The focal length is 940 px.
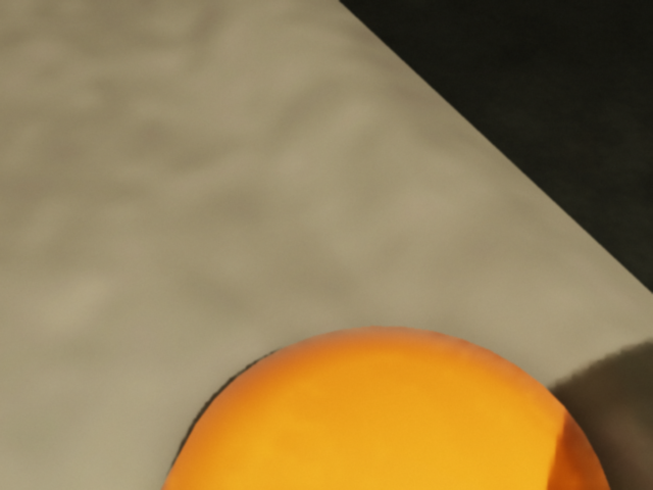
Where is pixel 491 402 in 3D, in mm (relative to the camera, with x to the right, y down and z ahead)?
(38, 36, 214)

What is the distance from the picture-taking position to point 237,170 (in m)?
0.33

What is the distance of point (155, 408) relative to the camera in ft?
0.85

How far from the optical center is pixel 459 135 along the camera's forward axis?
33.2cm

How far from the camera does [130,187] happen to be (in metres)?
0.33

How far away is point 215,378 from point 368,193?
8.6cm

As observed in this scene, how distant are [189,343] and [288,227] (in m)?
0.06

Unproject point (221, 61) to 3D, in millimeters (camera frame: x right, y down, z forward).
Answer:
(-42, -73, 372)

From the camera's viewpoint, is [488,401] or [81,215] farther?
[81,215]

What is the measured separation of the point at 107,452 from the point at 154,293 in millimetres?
57

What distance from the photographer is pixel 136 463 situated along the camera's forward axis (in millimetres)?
248

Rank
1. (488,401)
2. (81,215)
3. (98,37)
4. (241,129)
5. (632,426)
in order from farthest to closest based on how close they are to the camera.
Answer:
(98,37) > (241,129) > (81,215) > (632,426) > (488,401)

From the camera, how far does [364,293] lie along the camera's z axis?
0.29 metres

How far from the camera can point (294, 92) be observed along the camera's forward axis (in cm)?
35.1

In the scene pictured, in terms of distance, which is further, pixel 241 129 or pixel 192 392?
pixel 241 129

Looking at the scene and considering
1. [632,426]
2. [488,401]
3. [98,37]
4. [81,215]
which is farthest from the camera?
[98,37]

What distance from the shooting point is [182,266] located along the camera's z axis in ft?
0.98

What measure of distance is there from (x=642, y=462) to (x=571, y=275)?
0.206 ft

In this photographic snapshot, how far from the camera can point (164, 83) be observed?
1.202ft

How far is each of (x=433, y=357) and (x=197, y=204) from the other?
123 mm

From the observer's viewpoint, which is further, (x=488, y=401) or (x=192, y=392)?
(x=192, y=392)

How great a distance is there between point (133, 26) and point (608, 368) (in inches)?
9.64

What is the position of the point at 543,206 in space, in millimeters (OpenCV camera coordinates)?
(72, -13, 309)
